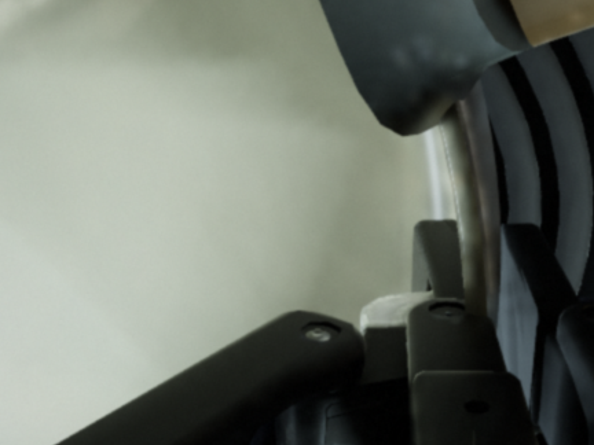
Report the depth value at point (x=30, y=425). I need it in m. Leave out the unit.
0.242

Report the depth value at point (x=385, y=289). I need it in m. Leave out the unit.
0.191

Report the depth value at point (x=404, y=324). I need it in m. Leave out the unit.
0.134

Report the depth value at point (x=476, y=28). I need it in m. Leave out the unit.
0.099

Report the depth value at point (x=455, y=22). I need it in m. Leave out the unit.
0.100

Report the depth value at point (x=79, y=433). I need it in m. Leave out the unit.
0.099

